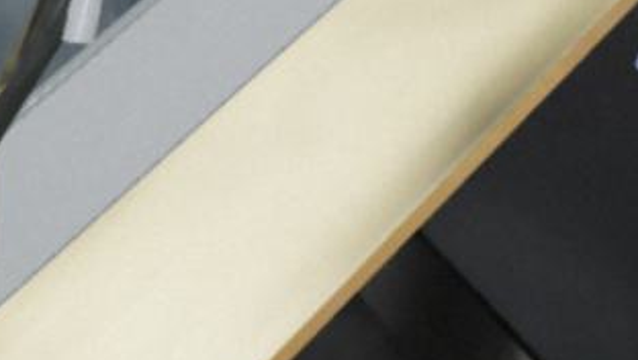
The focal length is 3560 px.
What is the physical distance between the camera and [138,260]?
2.973 feet

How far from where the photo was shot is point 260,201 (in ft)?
3.010

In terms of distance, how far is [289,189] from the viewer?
0.920 metres

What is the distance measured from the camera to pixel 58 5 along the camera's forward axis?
59.1 centimetres

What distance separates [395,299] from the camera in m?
1.819

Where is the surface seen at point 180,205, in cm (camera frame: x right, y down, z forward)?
(-3.5, 0.7, 91.4)

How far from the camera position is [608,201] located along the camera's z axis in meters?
1.720

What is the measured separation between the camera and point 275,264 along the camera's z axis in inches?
35.83

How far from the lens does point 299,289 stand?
2.978ft

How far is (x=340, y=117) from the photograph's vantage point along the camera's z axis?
3.054 ft
